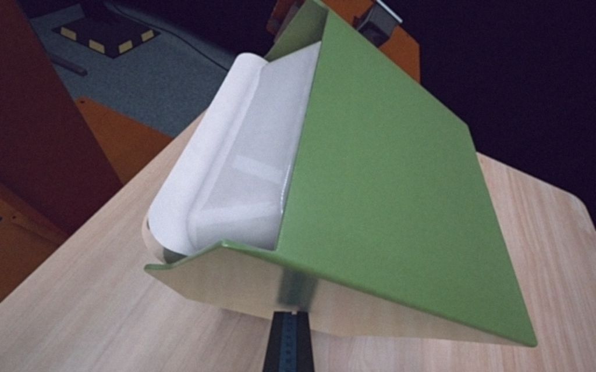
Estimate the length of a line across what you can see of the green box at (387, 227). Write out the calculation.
Real size ~ 17.0 cm
Opposite edges: (202, 119), (527, 309)
Apparent size = sqrt((527 - 202)**2 + (309 - 119)**2) = 376 px
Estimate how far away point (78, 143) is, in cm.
41.5
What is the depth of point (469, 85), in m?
1.228
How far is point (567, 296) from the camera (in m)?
0.305
